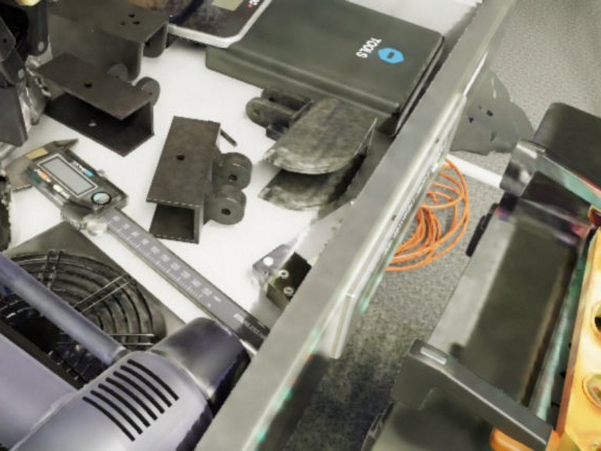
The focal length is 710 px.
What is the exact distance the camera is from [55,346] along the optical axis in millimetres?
358

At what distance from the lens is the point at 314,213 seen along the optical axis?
463mm

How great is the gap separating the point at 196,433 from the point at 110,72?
29.2cm

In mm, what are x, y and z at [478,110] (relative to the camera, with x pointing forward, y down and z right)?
(1794, -295, 455)

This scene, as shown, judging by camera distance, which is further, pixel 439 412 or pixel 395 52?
pixel 395 52

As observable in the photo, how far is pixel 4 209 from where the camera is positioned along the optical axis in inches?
15.30

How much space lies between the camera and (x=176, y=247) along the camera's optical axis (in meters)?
0.427

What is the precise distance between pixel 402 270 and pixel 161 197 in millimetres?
1147

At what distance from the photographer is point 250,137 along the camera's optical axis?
0.509m

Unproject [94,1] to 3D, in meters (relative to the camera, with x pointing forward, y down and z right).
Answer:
(0.528, -0.164, -0.151)

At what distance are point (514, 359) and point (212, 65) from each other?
12.25 inches

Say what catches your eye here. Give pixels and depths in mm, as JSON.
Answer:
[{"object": "digital caliper", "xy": [51, 165], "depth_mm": 447}, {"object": "black bracket", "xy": [111, 94], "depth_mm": 468}]

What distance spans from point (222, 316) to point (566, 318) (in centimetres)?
23.8

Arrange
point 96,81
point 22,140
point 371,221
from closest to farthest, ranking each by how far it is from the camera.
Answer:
point 371,221
point 22,140
point 96,81

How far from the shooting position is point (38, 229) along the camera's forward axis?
0.425 meters

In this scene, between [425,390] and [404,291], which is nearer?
[425,390]

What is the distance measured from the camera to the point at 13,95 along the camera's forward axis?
14.71 inches

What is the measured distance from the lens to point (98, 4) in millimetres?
526
